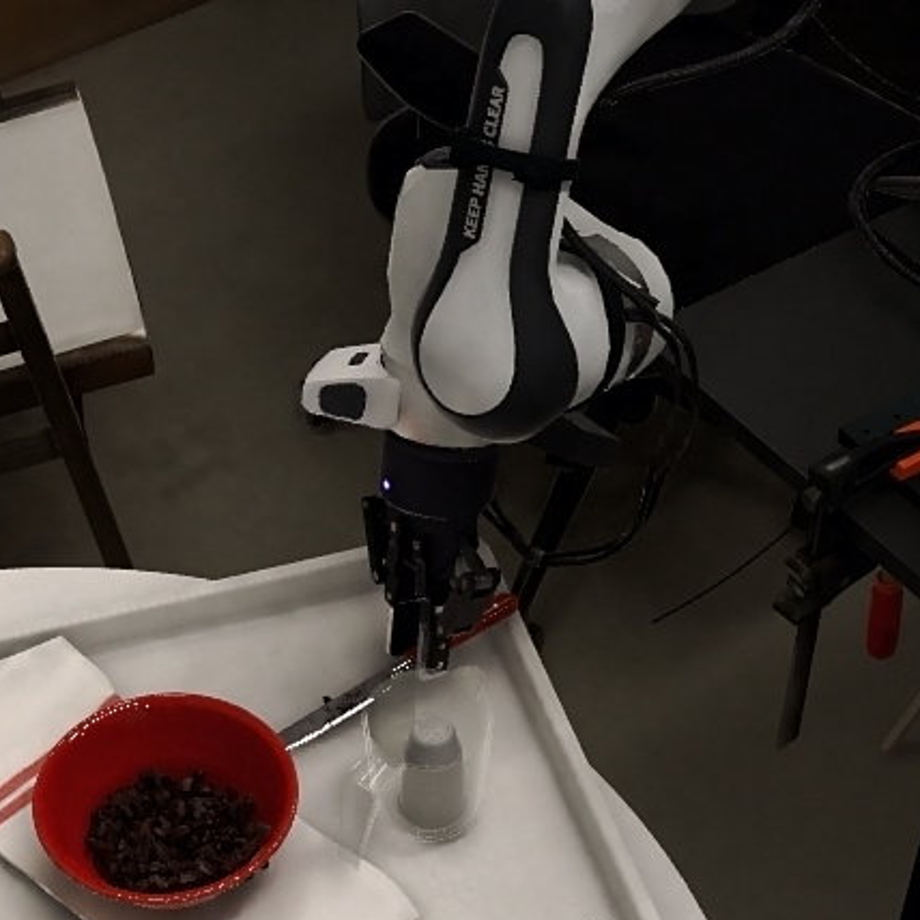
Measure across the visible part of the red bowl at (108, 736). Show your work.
Real span ≈ 16.2 cm
Opposite edges: (49, 857), (281, 741)
Apparent span = sqrt((281 - 49)^2 + (857 - 741)^2) = 259 px
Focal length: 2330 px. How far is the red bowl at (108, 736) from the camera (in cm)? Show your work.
Depth = focal length * real span / apparent span = 2330 * 16.2 / 259 = 145.7 cm
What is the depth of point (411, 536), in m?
1.510
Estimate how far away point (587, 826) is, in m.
1.465
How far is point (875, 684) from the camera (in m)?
2.532
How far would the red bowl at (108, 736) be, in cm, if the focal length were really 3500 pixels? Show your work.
Depth = focal length * real span / apparent span = 3500 * 16.2 / 259 = 218.9 cm
